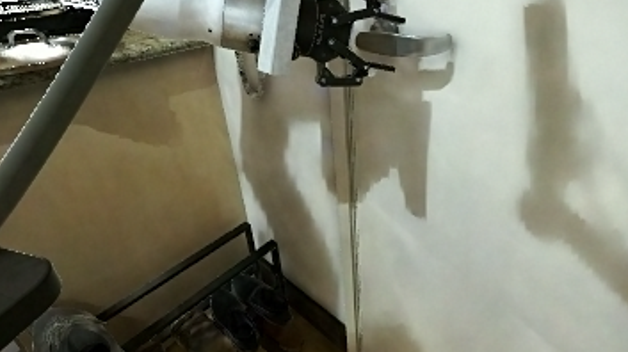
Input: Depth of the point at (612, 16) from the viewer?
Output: 0.313 m
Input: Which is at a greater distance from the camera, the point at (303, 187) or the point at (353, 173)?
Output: the point at (303, 187)
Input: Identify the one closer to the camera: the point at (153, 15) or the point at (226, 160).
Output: the point at (153, 15)
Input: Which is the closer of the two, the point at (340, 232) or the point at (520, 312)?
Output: the point at (520, 312)
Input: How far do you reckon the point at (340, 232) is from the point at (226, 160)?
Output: 0.436 m
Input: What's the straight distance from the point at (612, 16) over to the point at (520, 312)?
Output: 0.462 m
